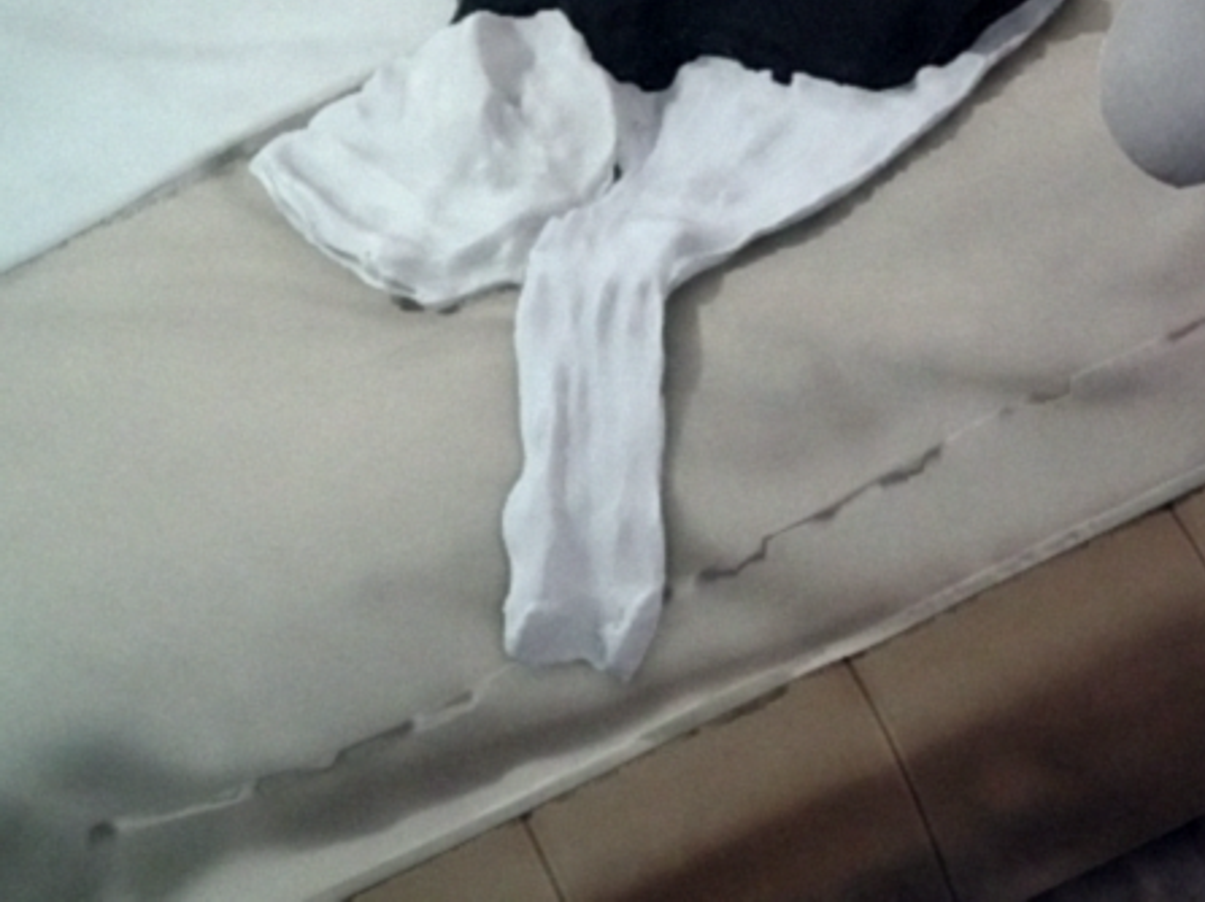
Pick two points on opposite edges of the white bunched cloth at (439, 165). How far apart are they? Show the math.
Real size ≈ 21.3 cm
Endpoints: (347, 267), (569, 23)
Size in pixels = √((569 - 347)² + (267 - 23)²) = 330 px
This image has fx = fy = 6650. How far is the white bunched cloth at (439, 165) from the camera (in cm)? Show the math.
Depth = focal length · real size / size in pixels = 6650 · 21.3 / 330 = 429.2 cm
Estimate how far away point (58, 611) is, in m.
4.095
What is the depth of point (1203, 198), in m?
4.150
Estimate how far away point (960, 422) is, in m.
4.134
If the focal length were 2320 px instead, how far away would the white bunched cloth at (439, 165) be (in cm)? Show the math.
Depth = focal length · real size / size in pixels = 2320 · 21.3 / 330 = 149.7 cm
